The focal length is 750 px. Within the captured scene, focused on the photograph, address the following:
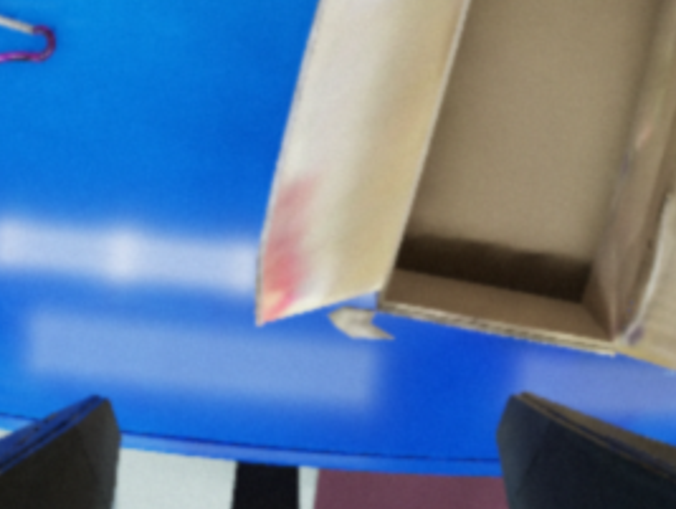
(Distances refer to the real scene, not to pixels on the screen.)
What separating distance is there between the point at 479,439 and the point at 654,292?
13.6 cm

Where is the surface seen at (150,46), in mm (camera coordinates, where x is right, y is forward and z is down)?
(-84, 318, -93)

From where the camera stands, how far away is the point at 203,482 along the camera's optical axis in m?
0.823

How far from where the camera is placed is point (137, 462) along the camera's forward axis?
81.2cm

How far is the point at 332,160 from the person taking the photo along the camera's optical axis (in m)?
0.250

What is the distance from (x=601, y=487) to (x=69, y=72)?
0.997 ft

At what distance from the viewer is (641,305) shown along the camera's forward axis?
292mm

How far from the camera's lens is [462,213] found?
34.1 centimetres

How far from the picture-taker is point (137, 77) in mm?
321

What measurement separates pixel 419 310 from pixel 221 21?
152 millimetres

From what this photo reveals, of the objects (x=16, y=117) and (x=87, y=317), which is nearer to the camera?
(x=16, y=117)

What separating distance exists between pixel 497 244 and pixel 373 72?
131 millimetres

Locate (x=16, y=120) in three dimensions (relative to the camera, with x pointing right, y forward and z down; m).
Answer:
(-0.150, 0.322, -0.062)

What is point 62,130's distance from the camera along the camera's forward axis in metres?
0.325

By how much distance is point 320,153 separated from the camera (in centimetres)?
24.5

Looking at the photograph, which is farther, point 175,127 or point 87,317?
point 87,317

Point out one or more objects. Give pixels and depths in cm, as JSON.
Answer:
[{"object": "brown cardboard box", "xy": [553, 163], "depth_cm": 33.8}]
